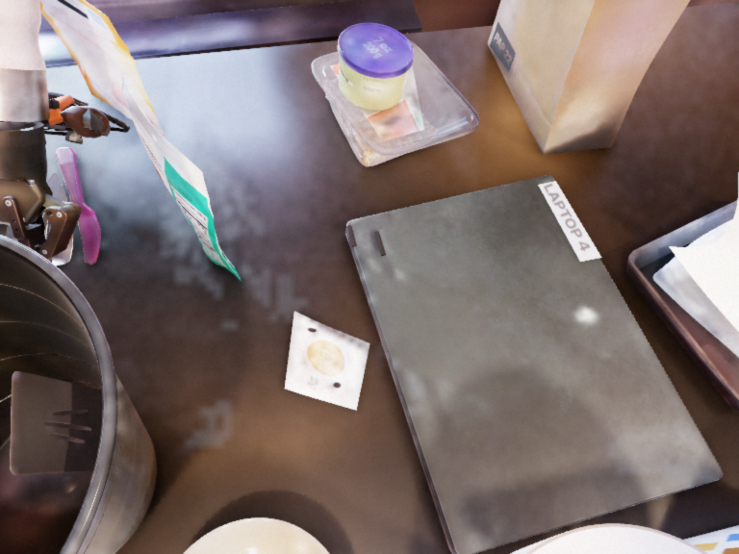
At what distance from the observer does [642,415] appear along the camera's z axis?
550 millimetres

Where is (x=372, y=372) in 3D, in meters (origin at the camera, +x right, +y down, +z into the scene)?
(0.004, 0.108, 0.572)

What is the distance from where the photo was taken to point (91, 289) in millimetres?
587

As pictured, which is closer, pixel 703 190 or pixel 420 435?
pixel 420 435

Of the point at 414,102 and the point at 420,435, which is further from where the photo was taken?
the point at 414,102

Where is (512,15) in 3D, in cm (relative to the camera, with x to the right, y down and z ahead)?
(19.9, -36.4, 71.0)

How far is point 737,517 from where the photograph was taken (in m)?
0.537

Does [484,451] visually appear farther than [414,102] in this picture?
No

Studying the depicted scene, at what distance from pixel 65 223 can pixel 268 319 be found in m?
0.230

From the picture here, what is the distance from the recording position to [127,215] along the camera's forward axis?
2.069ft

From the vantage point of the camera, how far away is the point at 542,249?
0.628m

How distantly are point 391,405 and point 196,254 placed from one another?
0.961 feet

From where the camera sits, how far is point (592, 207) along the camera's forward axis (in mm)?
690

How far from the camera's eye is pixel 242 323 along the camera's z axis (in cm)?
58.4

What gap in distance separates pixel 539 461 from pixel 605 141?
459mm

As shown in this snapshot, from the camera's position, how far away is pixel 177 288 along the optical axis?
0.596 metres

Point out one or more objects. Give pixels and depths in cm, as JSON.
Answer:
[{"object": "small white packet", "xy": [341, 360], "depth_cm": 57.2}, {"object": "closed laptop", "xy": [517, 387], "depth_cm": 55.3}, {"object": "purple plastic knife", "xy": [63, 155], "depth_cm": 65.2}, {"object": "metal turner", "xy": [25, 427], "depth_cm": 27.2}, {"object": "snack pouch", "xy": [195, 196], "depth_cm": 45.8}]

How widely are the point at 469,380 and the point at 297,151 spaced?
0.376 m
